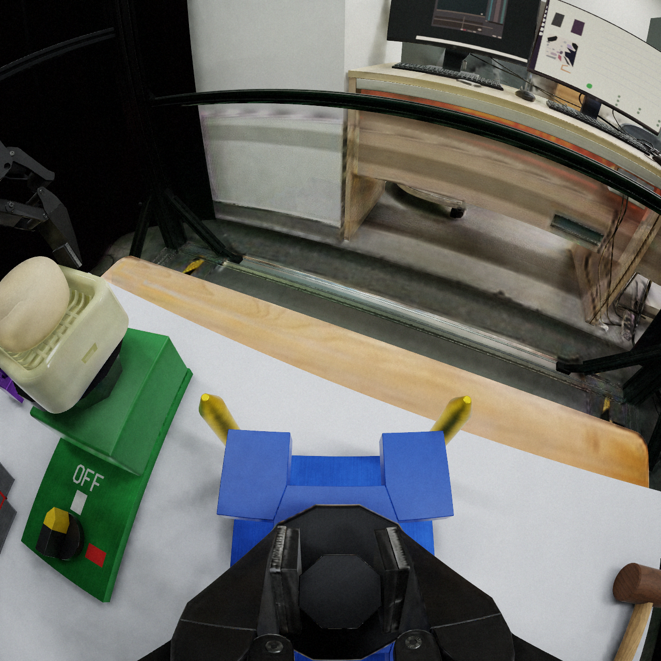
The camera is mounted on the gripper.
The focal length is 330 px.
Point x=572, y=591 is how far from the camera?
162 millimetres
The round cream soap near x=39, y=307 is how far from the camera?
140 millimetres
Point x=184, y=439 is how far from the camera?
260 millimetres
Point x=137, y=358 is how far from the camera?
238 millimetres
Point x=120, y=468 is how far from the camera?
228 millimetres
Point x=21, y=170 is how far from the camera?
141 millimetres
